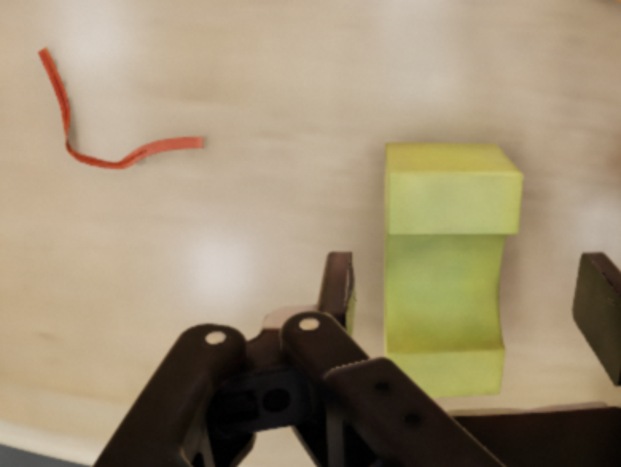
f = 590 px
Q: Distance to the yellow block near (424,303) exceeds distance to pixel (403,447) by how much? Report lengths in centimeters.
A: around 10.9 cm
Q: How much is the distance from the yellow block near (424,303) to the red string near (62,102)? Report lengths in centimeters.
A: around 14.2 cm
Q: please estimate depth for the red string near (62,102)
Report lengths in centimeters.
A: around 19.4 cm
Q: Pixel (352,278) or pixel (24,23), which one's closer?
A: pixel (352,278)
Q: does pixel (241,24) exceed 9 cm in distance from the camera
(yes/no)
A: yes
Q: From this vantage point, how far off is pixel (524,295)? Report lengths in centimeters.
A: around 20.7 cm
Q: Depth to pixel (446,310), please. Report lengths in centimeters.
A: around 18.6 cm
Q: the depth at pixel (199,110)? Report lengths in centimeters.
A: around 19.3 cm
